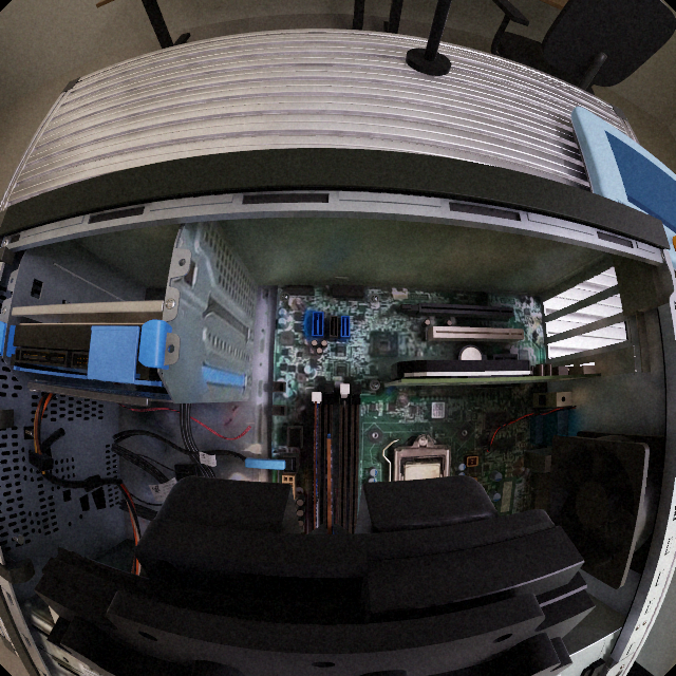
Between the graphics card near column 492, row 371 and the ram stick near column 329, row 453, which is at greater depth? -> graphics card
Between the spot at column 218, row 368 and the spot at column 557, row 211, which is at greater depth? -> spot at column 218, row 368
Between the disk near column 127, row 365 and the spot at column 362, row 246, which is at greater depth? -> spot at column 362, row 246
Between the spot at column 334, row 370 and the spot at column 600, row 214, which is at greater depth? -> spot at column 334, row 370
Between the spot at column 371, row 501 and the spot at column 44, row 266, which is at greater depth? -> spot at column 44, row 266
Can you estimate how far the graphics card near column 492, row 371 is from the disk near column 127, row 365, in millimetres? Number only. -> 195
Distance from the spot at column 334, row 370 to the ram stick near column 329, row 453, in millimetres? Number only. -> 130
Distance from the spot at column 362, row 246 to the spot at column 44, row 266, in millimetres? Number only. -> 206
